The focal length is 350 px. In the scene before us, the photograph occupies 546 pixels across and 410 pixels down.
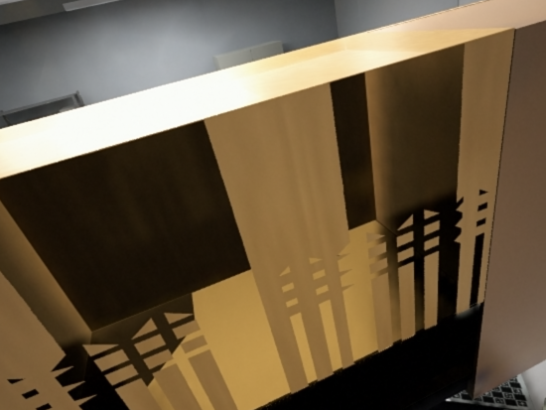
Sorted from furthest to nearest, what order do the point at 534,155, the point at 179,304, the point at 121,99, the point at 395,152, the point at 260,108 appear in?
1. the point at 179,304
2. the point at 395,152
3. the point at 121,99
4. the point at 534,155
5. the point at 260,108

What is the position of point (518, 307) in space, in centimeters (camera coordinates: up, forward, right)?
(-20.5, 68.3, 49.1)

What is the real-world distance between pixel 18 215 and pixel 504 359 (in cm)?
103.7

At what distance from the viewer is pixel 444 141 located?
599mm

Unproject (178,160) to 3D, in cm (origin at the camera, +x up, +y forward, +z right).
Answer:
(8.9, 71.1, -18.9)

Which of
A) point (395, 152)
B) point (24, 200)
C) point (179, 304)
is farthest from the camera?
point (179, 304)

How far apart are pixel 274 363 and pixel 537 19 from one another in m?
0.645

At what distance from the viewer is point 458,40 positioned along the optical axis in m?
0.426

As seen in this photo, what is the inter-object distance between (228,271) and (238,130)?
551 mm

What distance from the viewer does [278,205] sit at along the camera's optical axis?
41.6cm

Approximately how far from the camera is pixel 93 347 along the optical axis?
414 mm

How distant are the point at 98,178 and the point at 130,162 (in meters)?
0.065

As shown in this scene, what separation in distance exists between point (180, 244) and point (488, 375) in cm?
74.7

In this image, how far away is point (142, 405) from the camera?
1.551 ft

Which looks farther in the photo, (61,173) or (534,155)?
(61,173)

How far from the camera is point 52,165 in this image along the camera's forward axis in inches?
25.39

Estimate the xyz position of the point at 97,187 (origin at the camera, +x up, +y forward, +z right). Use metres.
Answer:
(0.034, 0.684, -0.335)

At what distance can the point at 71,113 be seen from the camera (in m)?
0.581

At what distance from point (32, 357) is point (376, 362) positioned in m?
0.514

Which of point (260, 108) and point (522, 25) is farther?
point (522, 25)

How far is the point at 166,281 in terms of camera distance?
31.98 inches

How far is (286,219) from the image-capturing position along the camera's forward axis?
42.7 cm

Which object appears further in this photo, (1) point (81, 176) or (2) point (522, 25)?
(1) point (81, 176)
